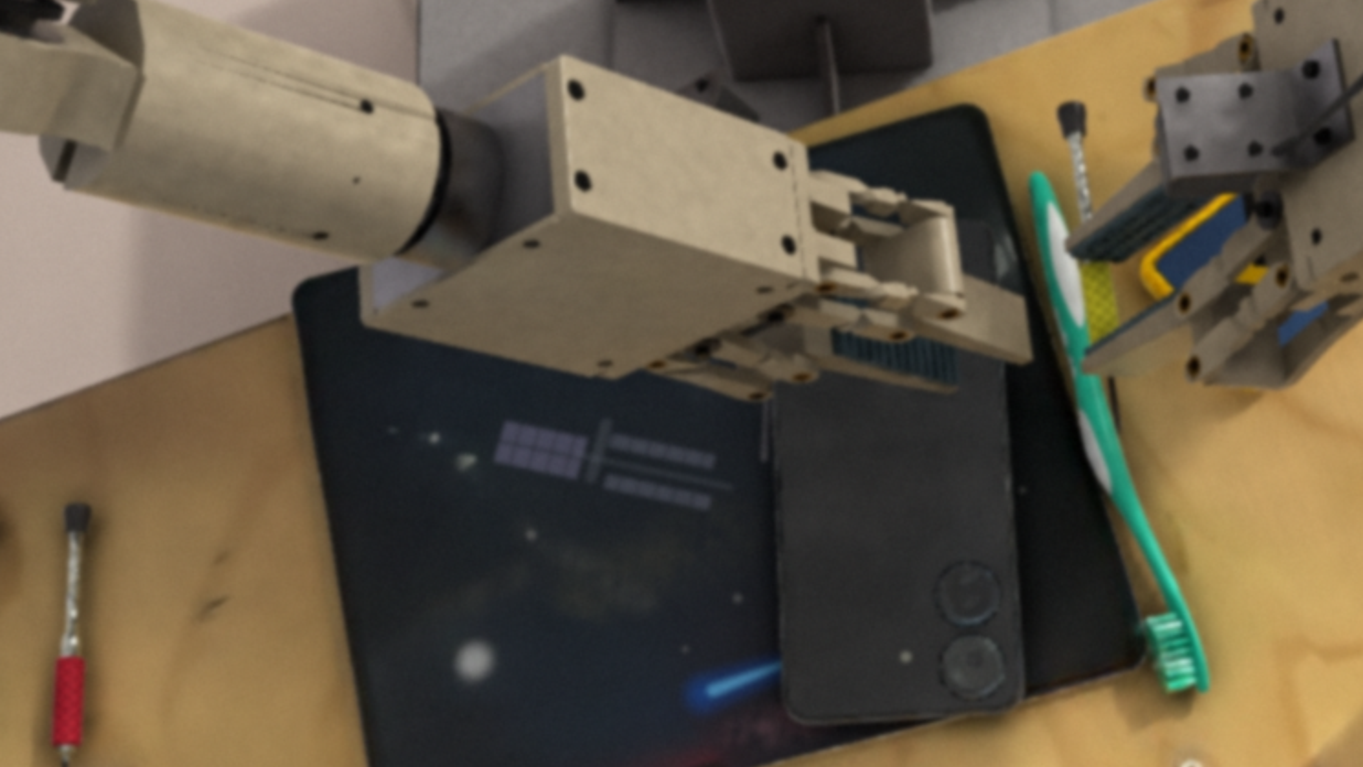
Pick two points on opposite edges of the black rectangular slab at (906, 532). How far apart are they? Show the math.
True span ~ 7.6 cm
Edge pixels: (781, 540), (1007, 526)
Apparent span = sqrt((1007 - 781)**2 + (540 - 526)**2) = 226 px
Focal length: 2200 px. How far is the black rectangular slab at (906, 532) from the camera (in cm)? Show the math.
Distance from the camera = focal length * true span / apparent span = 2200 * 7.6 / 226 = 74.0 cm
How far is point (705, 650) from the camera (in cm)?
73.9
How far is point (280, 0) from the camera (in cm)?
166.3
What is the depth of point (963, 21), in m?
1.290
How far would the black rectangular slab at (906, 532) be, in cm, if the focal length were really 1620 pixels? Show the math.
Distance from the camera = focal length * true span / apparent span = 1620 * 7.6 / 226 = 54.5 cm
